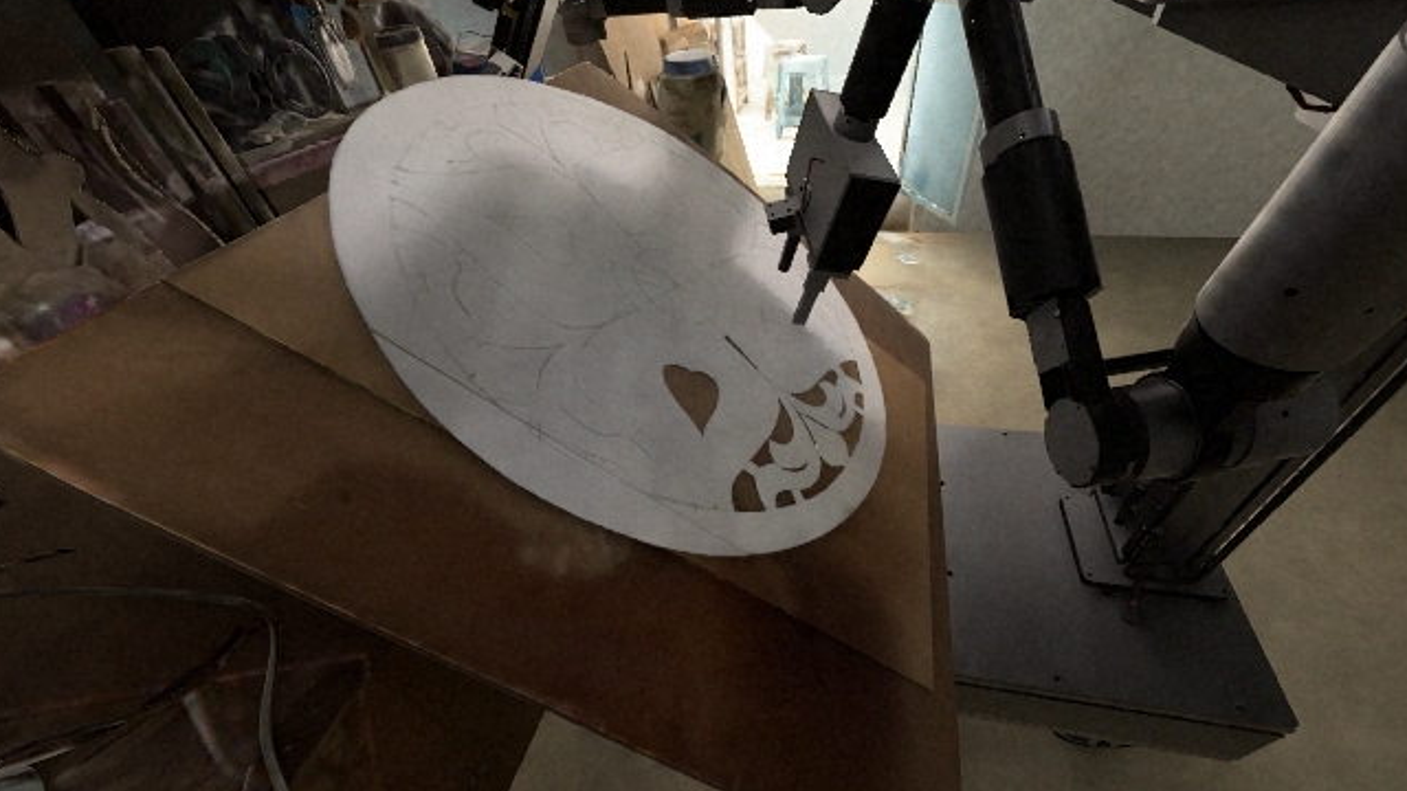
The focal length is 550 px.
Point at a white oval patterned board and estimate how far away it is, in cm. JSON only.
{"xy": [563, 293], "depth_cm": 49.6}
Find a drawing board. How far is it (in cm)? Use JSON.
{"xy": [840, 732], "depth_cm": 42.9}
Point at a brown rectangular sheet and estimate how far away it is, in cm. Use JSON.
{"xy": [856, 589], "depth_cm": 51.4}
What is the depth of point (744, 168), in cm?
173.1
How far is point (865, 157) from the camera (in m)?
0.448
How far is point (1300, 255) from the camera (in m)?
0.217
